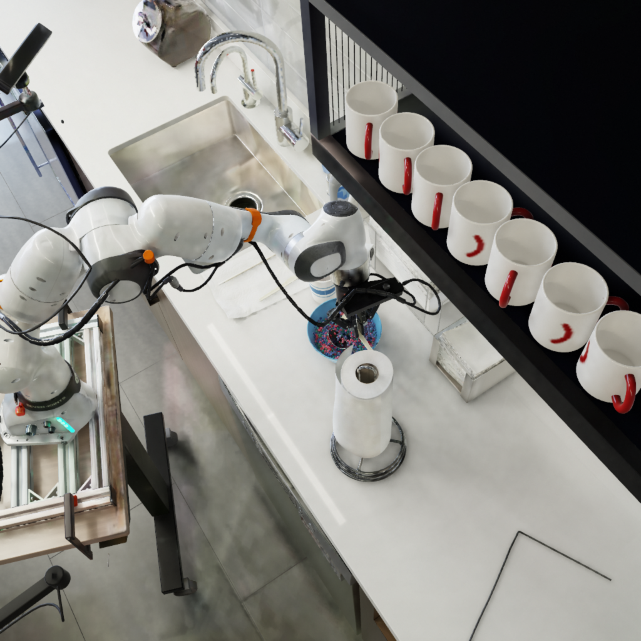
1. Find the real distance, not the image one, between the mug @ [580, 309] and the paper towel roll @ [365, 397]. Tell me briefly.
0.45 metres
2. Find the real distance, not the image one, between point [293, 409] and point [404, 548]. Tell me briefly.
0.40 metres
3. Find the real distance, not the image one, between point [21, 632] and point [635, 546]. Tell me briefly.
1.83 metres
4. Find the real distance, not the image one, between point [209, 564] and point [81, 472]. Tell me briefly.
0.83 metres
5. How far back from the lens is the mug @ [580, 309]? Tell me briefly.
1.00 metres.
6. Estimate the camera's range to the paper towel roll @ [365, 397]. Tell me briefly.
Its depth is about 1.32 metres.
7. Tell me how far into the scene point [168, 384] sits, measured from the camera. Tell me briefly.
I'd say 2.71 metres.
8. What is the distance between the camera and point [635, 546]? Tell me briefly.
1.47 metres from the camera.
